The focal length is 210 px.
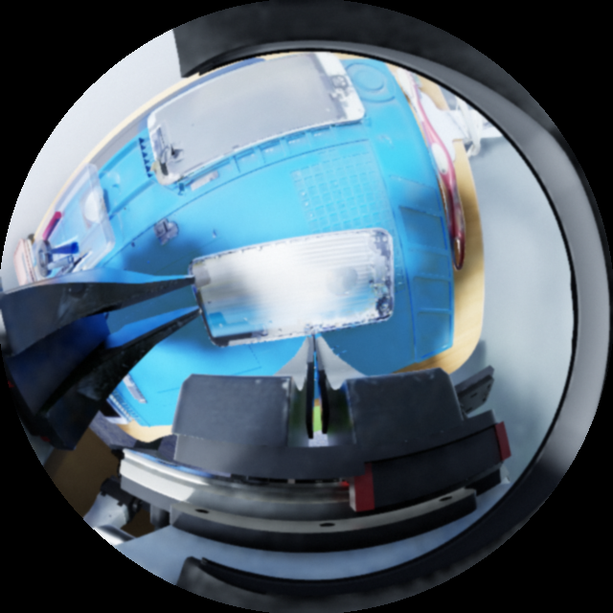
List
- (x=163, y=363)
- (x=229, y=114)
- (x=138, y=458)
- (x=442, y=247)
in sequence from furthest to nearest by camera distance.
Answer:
(x=163, y=363) > (x=442, y=247) > (x=229, y=114) > (x=138, y=458)

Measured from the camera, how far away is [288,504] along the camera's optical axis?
0.078 ft

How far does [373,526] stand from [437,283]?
194 mm

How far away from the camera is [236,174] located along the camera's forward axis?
4.87 inches

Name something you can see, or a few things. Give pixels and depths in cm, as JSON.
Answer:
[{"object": "clear plastic tool box", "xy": [87, 238], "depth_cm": 11.6}, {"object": "phone screen assembly", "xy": [207, 113], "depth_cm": 9.2}, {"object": "silver phone housing", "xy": [294, 283], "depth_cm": 15.8}]

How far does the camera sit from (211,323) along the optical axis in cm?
16.5

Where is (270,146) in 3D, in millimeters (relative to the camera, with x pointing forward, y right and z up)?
(119, -25, 114)

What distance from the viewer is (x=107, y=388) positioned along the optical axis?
6.5 centimetres

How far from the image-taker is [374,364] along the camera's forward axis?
0.645 feet

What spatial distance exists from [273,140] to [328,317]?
14.3 centimetres

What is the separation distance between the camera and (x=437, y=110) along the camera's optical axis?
0.103 meters

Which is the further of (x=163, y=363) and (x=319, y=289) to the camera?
(x=163, y=363)

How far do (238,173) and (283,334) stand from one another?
12.9cm

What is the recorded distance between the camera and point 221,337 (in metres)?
0.172

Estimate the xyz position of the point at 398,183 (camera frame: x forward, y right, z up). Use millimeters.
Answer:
(133, 70, 94)

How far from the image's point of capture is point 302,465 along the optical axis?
0.078ft

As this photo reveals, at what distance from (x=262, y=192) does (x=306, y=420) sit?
14.1 centimetres

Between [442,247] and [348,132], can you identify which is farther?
[442,247]
